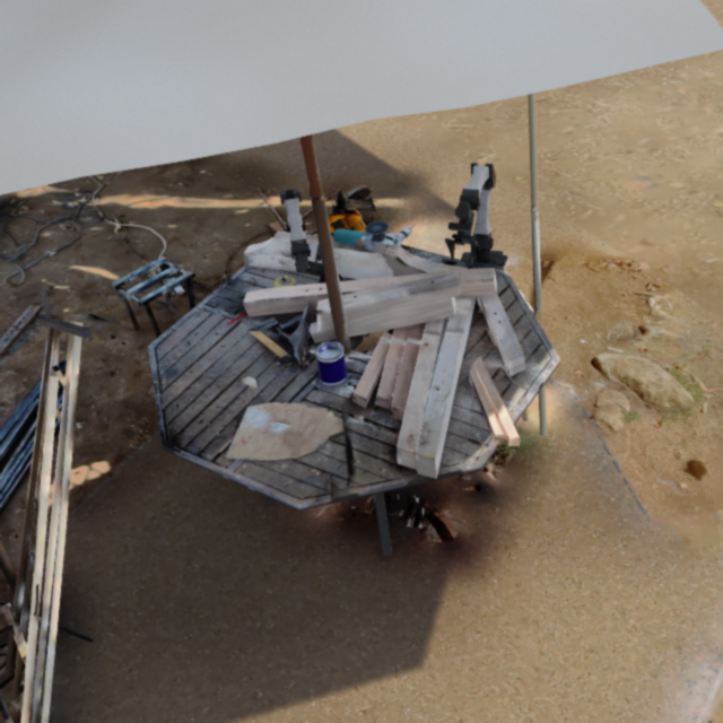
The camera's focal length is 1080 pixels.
how far away is the spot at 429,469 from the camera in this shot
Roughly 3.70 m.
At what distance from the camera does the metal stand at 131,294 appear?
Roughly 5.56 m.
How far is the pale wooden beam at 452,355 from where the picture was taken?
Roughly 4.06 m.
What's the distance from my viewpoint to the spot at 416,367?
Roughly 4.04 m.
